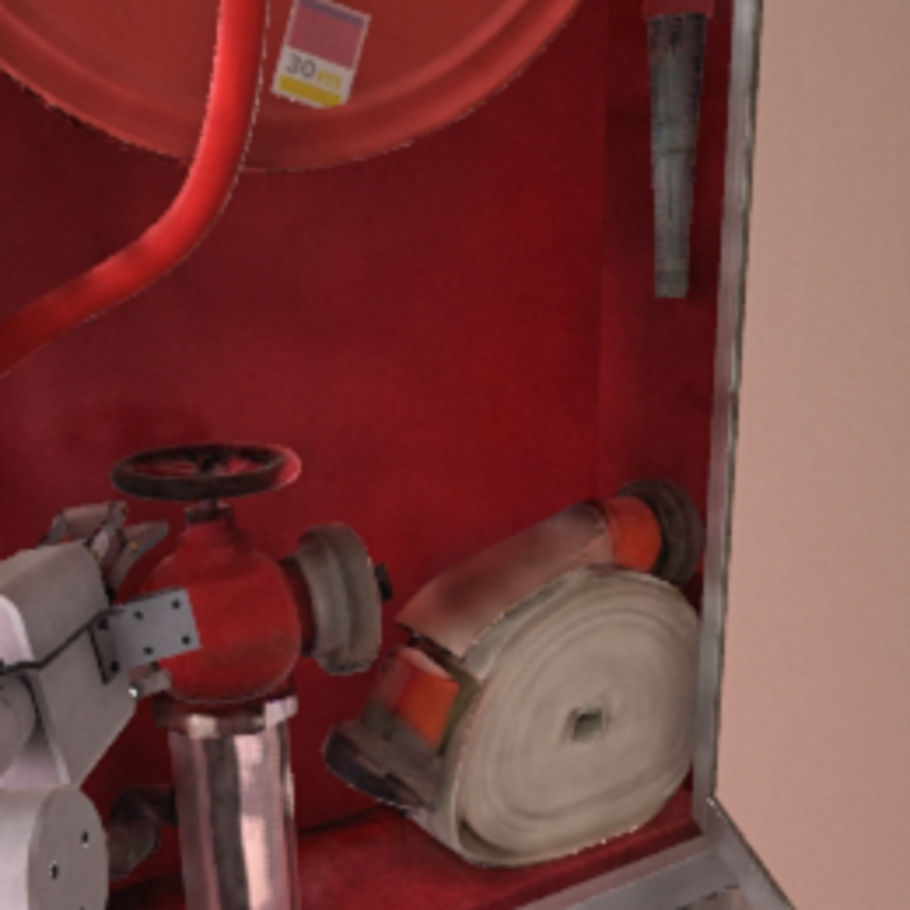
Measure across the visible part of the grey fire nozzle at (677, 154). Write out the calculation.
Actual size ~ 19.3 cm
Edges: (677, 14), (677, 296)
Size in pixels = 296 - 14 = 282 px
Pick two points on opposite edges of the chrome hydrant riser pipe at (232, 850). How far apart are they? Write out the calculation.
Actual size ~ 7.7 cm
Edges: (182, 857), (293, 842)
Size in pixels = sqrt((293 - 182)**2 + (857 - 842)**2) = 112 px
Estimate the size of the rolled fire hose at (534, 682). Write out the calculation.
Actual size ~ 26.6 cm
Edges: (471, 556), (612, 837)
Size in pixels = sqrt((612 - 471)**2 + (837 - 556)**2) = 314 px
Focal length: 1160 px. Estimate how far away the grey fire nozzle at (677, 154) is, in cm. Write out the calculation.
Distance = focal length * actual size / size in pixels = 1160 * 19.3 / 282 = 79.4 cm
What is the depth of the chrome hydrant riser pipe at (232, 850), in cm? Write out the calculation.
Distance = focal length * actual size / size in pixels = 1160 * 7.7 / 112 = 79.8 cm
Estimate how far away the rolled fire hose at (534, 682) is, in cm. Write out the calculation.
Distance = focal length * actual size / size in pixels = 1160 * 26.6 / 314 = 98.3 cm
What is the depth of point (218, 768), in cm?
77.5
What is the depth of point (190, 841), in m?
0.804
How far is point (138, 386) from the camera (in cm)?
82.8
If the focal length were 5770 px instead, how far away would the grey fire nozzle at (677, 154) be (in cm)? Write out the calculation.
Distance = focal length * actual size / size in pixels = 5770 * 19.3 / 282 = 394.9 cm
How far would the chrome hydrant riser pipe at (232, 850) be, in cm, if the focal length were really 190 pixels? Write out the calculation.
Distance = focal length * actual size / size in pixels = 190 * 7.7 / 112 = 13.1 cm
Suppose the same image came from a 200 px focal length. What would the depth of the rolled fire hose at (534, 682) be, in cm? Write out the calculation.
Distance = focal length * actual size / size in pixels = 200 * 26.6 / 314 = 16.9 cm
